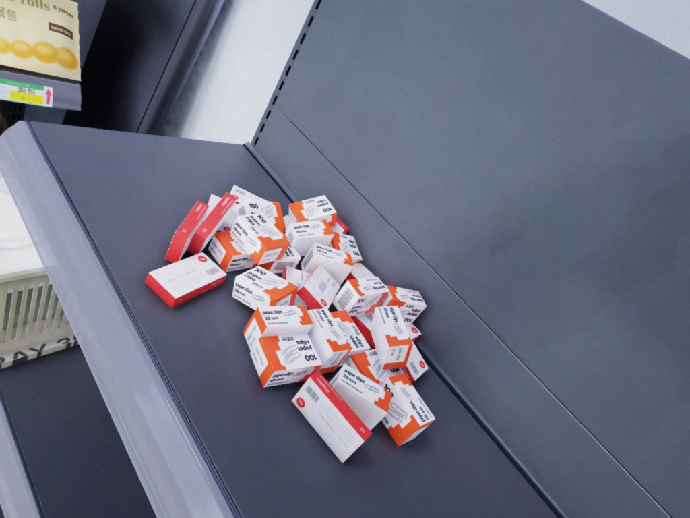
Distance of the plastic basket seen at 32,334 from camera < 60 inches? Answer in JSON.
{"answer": true}

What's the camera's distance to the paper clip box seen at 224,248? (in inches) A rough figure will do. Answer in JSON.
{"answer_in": 18}

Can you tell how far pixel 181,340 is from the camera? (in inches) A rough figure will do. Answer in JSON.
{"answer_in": 15}

